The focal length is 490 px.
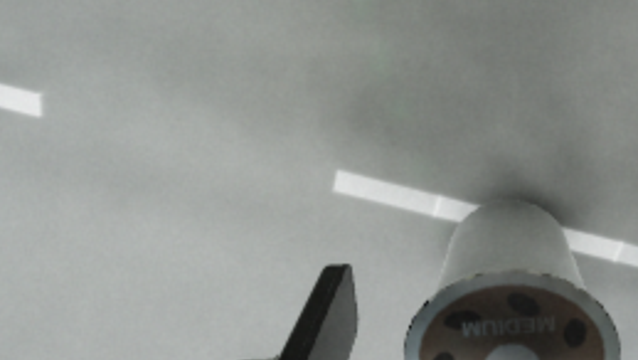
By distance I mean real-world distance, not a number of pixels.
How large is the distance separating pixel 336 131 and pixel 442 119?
0.102 feet

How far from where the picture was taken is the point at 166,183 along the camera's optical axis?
0.580 ft

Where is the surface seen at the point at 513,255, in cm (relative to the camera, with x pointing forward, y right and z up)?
(11.3, 4.8, -1.8)

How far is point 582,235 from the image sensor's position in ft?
0.453

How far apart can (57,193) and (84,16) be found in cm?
5.9

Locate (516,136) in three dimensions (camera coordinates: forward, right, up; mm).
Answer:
(131, 57, 12)

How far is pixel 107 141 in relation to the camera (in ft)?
0.577

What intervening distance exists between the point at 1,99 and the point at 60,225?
0.042 metres

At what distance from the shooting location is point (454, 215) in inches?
5.90

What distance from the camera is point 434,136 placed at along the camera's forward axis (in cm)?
14.0

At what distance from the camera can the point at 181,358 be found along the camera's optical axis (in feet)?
0.696

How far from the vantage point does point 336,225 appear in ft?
0.541

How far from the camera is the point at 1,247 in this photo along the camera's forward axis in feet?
0.684
